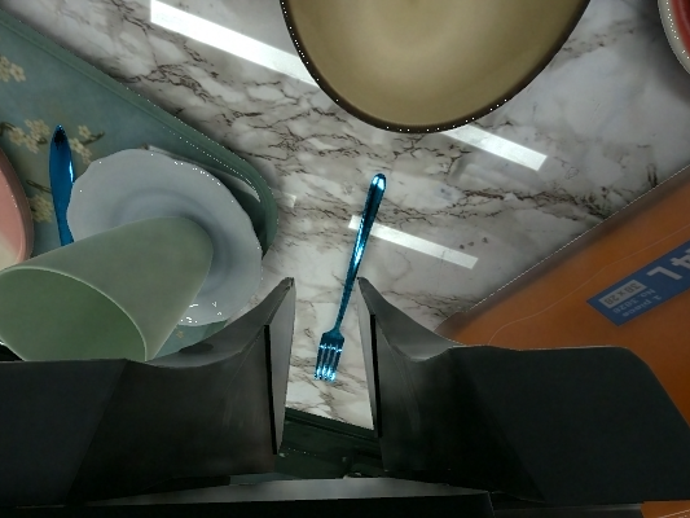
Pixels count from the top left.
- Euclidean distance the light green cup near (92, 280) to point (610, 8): 12.3 in
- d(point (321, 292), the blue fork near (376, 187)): 4.3 in
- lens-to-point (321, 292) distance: 10.5 in
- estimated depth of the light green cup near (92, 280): 4.9 in
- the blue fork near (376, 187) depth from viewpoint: 8.5 in
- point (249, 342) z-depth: 3.0 in
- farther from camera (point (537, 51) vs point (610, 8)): Point (610, 8)
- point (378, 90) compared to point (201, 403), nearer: Point (201, 403)
